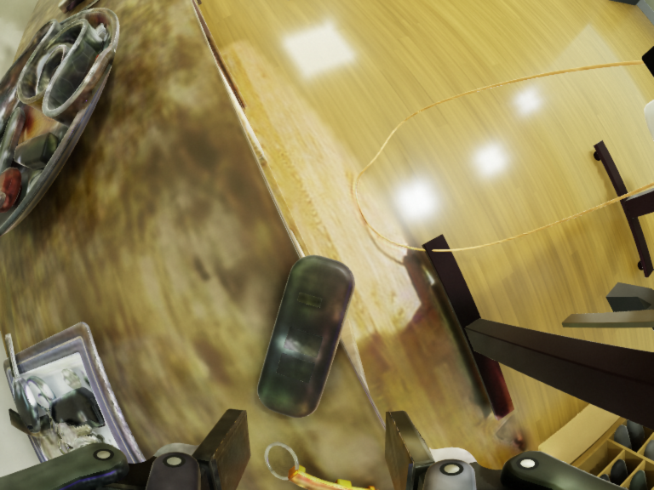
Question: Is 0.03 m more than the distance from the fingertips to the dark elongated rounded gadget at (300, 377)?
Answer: No

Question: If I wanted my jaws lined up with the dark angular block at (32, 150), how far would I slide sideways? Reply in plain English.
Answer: The lateral move that lines the hand up with the dark angular block at (32, 150) is 0.266 m to the left.

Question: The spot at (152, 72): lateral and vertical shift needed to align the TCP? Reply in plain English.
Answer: To face the spot at (152, 72) head-on, the hand should translate 0.148 m to the left and 0.228 m up.

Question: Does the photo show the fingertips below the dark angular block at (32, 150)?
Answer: Yes.

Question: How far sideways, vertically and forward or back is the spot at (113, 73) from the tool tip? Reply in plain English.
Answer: Seen from the gripper's frame, the fingertips reach the spot at (113, 73) by moving 0.202 m to the left, 0.244 m up and 0.080 m forward.

